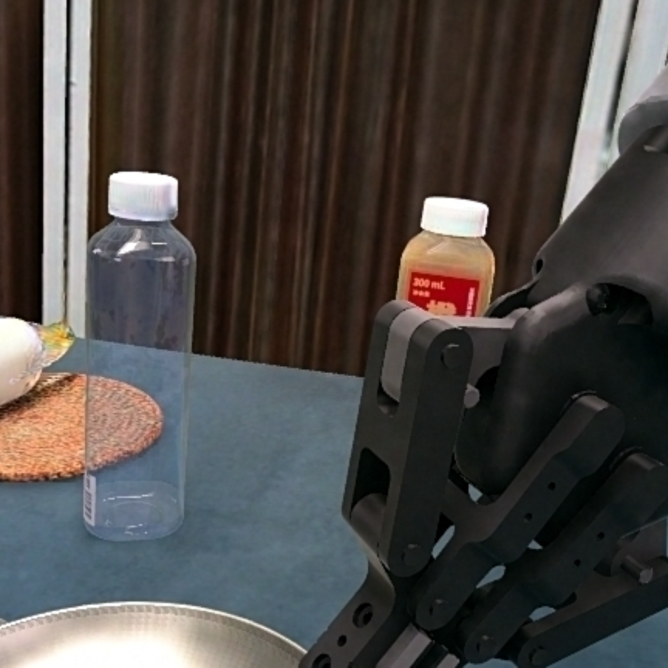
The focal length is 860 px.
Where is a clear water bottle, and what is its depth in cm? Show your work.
Position in the image: (138, 388)
Edge pixels: (137, 539), (142, 219)
Size in pixels = √((142 - 137)² + (539 - 219)²) = 320 px
Actual size ≈ 15.6 cm
Distance from the camera = focal length × actual size / size in pixels = 860 × 15.6 / 320 = 41.9 cm
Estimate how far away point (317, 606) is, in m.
0.389
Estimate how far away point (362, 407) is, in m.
0.206
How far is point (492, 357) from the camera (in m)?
0.199
